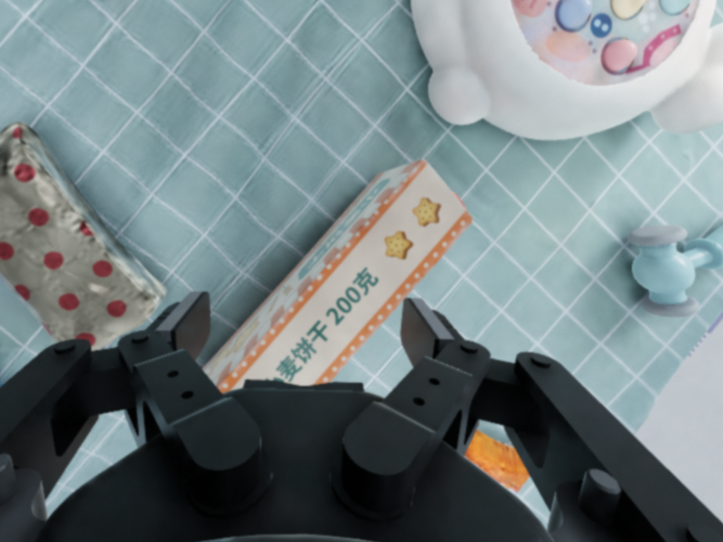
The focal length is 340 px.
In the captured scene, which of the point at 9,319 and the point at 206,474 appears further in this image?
the point at 9,319

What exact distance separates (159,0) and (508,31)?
0.242 m

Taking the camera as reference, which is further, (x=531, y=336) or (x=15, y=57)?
(x=531, y=336)

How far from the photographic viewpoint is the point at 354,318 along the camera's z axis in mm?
198

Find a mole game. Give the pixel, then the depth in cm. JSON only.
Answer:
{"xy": [519, 17], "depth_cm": 22.2}

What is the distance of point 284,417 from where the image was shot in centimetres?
7.7

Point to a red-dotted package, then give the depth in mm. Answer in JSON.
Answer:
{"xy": [20, 177], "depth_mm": 169}

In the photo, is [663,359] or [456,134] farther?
[663,359]

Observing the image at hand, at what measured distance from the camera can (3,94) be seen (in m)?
0.186

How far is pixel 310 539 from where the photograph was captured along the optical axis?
0.101ft

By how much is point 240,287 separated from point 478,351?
194mm

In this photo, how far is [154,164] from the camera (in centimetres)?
22.1

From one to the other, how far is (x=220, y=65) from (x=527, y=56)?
213 millimetres

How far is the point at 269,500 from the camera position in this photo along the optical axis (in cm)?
5.9

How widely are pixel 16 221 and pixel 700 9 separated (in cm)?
47.3

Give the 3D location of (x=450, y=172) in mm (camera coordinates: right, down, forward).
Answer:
(68, -84, 283)

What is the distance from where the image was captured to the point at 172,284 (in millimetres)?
244

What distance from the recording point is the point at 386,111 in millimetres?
258

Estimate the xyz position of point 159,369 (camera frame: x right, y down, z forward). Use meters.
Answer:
(-0.049, 0.023, 0.077)

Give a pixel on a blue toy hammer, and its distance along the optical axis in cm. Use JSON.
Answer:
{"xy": [670, 278], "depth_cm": 31.0}
